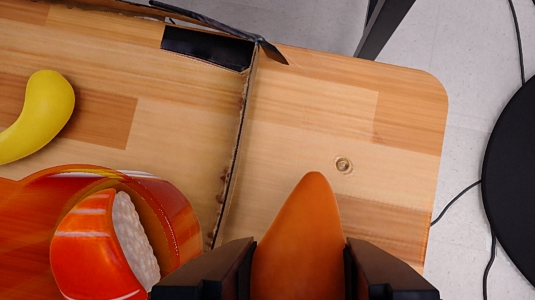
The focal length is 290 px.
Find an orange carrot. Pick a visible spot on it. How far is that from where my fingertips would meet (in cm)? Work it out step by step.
Where the fingertips would meet: pixel (298, 267), depth ≈ 10.3 cm
Orange carrot: pixel (308, 266), depth ≈ 8.1 cm
Ahead = object depth - fingertip depth = 8.1 - 10.3 = -2.2 cm
Right of the fingertips ≈ 0.3 cm
Down from the fingertips ≈ -1.0 cm
Straight-line distance = √(ahead² + right² + down²) = √((-2.2)² + 0.3² + (-1.0)²) = 2.4 cm
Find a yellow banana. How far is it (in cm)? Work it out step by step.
Position in the image: (38, 116)
Opposite edges: (16, 160), (61, 75)
Size in the image = √((61 - 16)² + (160 - 75)²) = 96 px
Physical size ≈ 4.8 cm
Distance from the camera = focal length × physical size / size in the image = 290 × 4.8 / 96 = 14.5 cm
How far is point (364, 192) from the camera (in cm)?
15.6
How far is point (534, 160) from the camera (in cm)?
64.9
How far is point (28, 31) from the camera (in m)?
0.17
